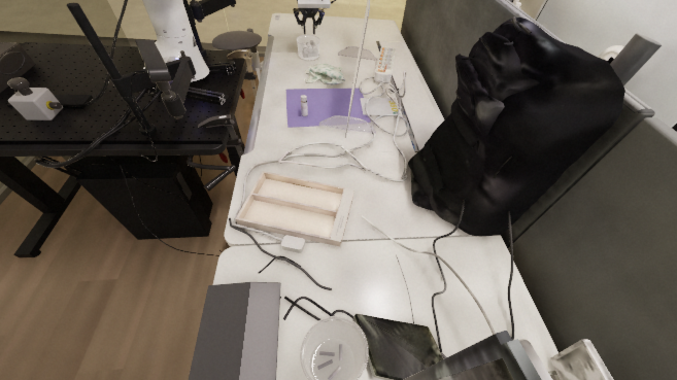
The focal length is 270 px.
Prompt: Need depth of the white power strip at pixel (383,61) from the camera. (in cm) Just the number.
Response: 131.3

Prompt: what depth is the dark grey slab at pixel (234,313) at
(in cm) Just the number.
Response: 54.3

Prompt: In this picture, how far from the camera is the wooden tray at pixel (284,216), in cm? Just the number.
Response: 76.2

